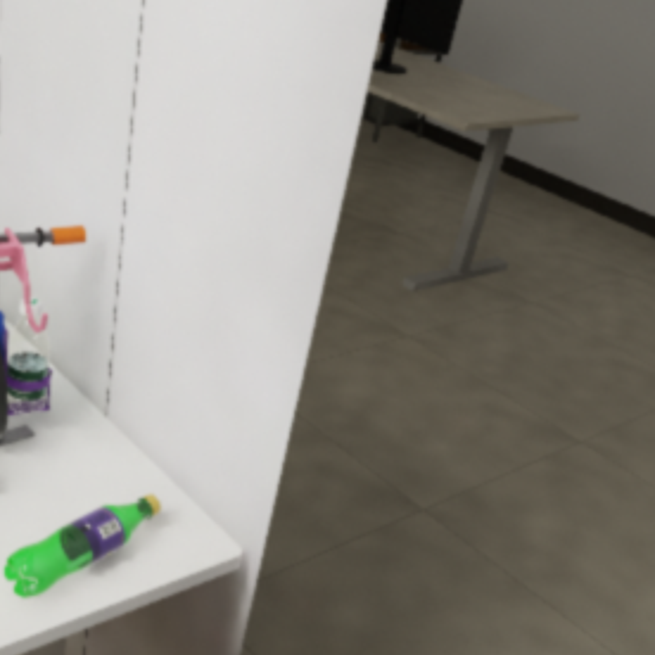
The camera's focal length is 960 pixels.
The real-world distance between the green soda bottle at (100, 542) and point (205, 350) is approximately 29 cm.
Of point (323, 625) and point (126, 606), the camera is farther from point (323, 625).
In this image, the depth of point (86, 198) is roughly 145 cm.
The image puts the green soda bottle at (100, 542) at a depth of 119 cm.
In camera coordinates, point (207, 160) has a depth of 122 cm.
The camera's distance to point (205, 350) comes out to 129 cm.
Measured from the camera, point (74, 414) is 152 cm away.
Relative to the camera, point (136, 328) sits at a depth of 141 cm.
